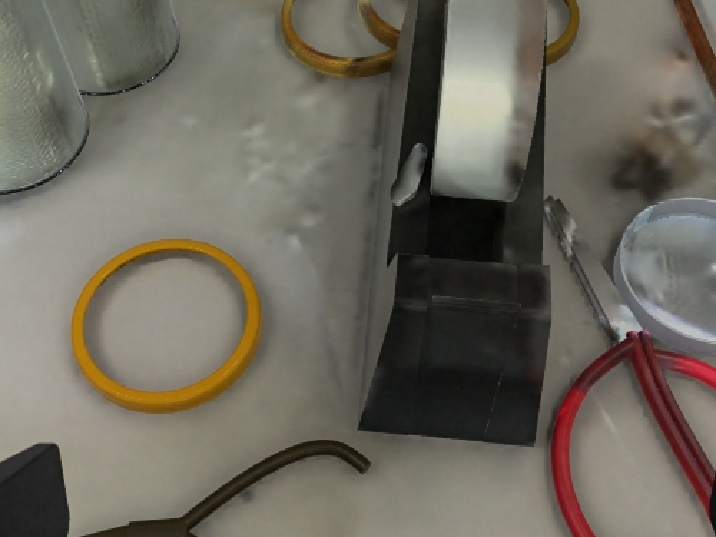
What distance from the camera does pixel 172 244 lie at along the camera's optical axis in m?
0.37

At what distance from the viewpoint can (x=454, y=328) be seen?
27.4 cm

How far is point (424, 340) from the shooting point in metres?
0.28

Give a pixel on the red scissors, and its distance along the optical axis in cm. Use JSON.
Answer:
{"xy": [607, 297], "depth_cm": 36.0}

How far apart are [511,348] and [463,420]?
0.177 ft

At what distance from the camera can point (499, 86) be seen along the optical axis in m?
0.27

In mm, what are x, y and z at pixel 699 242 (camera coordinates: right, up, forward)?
(146, 11, 379)

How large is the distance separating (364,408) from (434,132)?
10.4cm

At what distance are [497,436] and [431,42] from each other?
0.494 ft

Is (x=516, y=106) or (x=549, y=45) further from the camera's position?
(x=549, y=45)

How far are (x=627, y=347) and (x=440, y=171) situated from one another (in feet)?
0.37

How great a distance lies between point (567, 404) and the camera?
1.094 feet

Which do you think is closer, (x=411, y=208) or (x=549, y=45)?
(x=411, y=208)

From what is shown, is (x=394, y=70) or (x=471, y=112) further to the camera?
(x=394, y=70)

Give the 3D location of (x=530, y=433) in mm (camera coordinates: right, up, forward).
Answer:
(62, -59, 323)

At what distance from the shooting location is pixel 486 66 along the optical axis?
269 millimetres

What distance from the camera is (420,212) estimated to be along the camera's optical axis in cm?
31.8

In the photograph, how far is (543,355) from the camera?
28.0 cm

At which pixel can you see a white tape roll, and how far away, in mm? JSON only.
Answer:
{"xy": [471, 105], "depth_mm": 273}

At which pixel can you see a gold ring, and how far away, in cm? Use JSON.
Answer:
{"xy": [108, 385], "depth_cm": 33.5}
